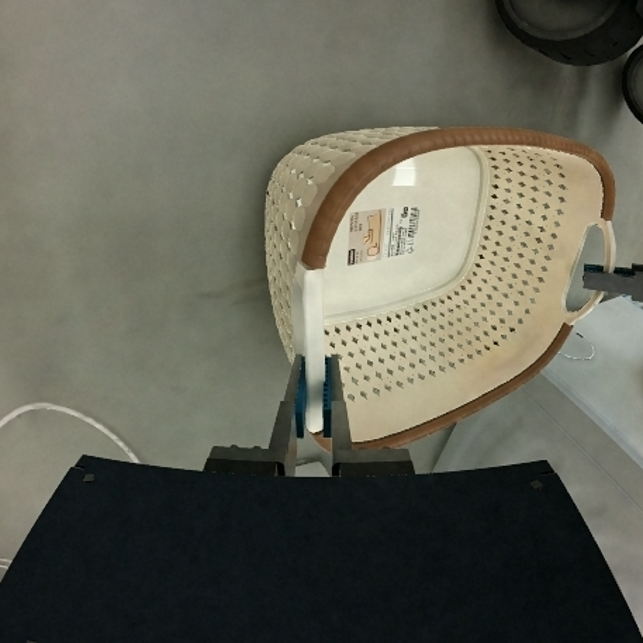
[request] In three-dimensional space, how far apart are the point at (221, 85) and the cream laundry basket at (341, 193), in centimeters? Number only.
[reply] 16.9
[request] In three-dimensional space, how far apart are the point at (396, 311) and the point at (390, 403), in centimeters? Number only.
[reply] 12.4
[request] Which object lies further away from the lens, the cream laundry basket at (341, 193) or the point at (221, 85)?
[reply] point at (221, 85)
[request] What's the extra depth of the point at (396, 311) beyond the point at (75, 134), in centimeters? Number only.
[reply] 19.9
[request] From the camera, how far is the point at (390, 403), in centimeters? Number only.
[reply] 30.8
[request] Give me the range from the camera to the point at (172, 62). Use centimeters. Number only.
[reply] 20.4
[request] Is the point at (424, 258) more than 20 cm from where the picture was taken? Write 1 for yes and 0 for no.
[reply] 1
